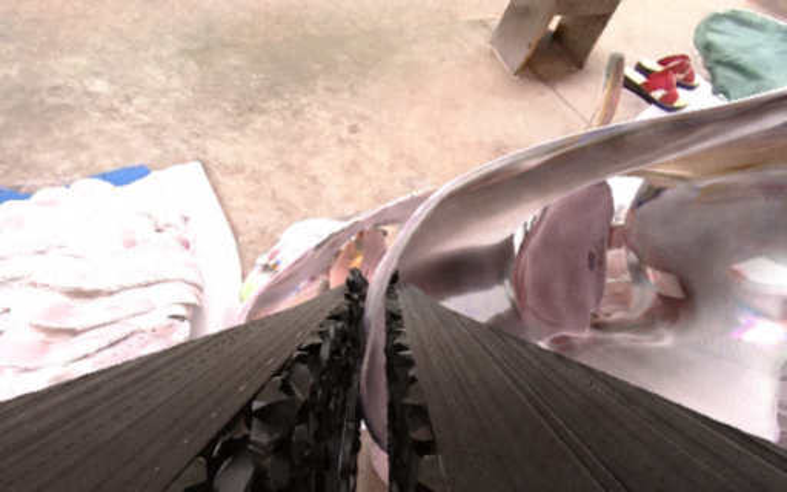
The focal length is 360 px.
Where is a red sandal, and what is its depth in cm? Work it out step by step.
Position in the image: (660, 89)
Edge pixels: (656, 105), (658, 71)
Apparent span = sqrt((658 - 656)**2 + (105 - 71)**2) = 34 px
Real span ~ 11.0 cm
Distance from the camera = focal length * real span / apparent span = 360 * 11.0 / 34 = 116.5 cm
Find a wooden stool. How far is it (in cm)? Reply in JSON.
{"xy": [583, 26], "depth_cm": 114.6}
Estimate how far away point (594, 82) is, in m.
1.197
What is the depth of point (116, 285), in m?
0.482
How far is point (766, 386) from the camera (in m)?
0.153
